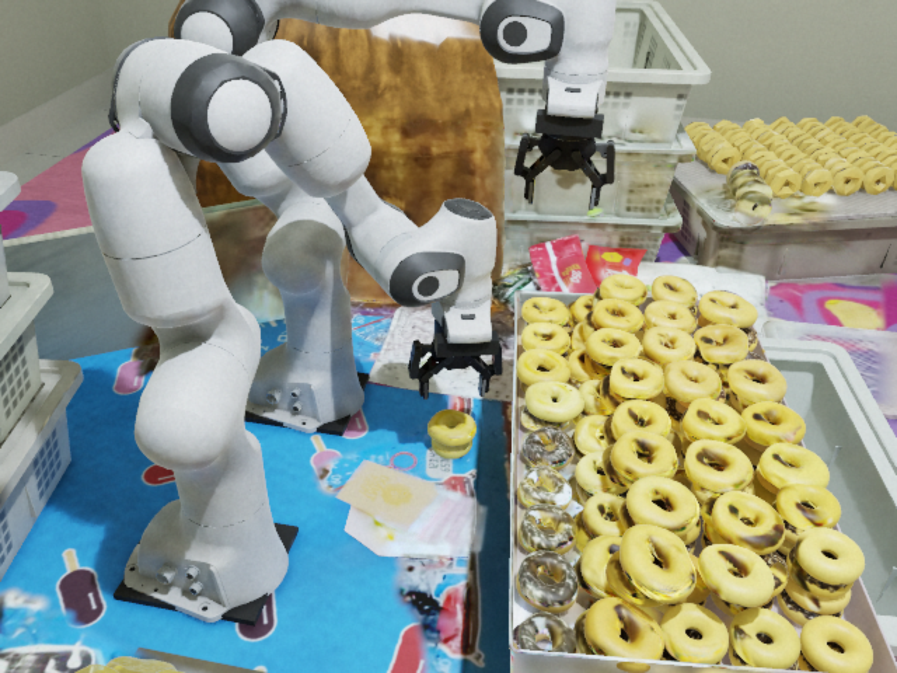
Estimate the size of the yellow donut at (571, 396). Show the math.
True span ≈ 8.2 cm
Opposite edges: (525, 401), (584, 401)
Span in the image = 584 − 525 = 59 px
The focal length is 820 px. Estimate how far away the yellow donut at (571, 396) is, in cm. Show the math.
Depth = focal length × true span / span in the image = 820 × 8.2 / 59 = 114.0 cm
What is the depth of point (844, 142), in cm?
197.7
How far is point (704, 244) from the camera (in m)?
1.893
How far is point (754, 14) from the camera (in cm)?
233.7
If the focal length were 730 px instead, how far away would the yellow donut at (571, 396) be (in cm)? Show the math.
Depth = focal length × true span / span in the image = 730 × 8.2 / 59 = 101.5 cm
